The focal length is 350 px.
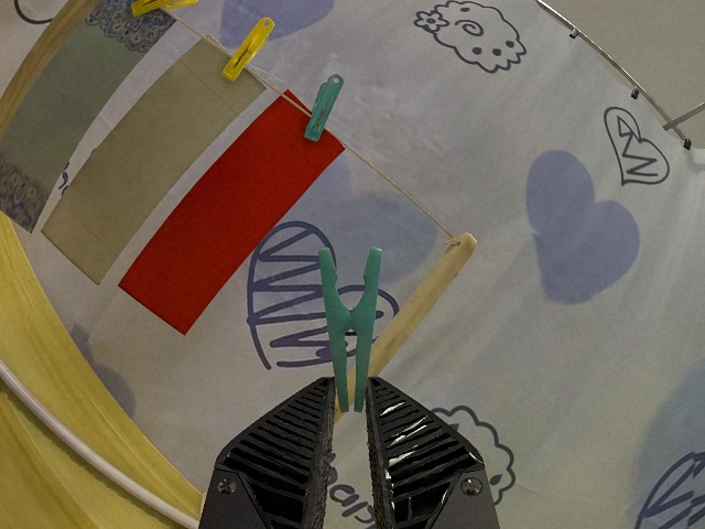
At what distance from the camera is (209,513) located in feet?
0.20

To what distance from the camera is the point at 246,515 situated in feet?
0.20

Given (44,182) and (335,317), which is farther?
(44,182)

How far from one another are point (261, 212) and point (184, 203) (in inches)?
2.42

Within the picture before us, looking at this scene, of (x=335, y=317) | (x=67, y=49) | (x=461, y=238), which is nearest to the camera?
(x=335, y=317)

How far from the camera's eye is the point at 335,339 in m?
0.12

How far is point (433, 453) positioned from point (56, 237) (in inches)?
11.49

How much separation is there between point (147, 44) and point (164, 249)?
6.47 inches

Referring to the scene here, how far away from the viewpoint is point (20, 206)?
0.18 m

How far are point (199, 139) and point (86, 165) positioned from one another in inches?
3.71

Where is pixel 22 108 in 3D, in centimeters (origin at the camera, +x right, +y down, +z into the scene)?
(-25.6, -12.1, 16.4)

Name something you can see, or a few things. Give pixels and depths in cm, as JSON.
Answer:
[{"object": "wooden drying stand", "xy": [398, 326], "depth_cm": 32.1}, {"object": "grey-green rectangular strip", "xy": [54, 109], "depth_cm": 17.9}, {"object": "teal clothes clip", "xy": [366, 310], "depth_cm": 11.7}, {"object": "yellow clothes clip", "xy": [249, 49], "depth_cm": 22.4}, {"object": "red rectangular strip", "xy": [208, 255], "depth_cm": 25.8}]

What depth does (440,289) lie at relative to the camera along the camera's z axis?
31.8cm

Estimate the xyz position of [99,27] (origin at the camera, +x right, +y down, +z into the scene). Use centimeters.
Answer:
(-19.8, -18.6, 17.7)

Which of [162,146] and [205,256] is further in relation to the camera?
[205,256]

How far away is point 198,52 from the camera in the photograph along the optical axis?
0.707 feet

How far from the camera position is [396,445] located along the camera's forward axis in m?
0.08

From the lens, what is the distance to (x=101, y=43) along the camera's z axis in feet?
0.60
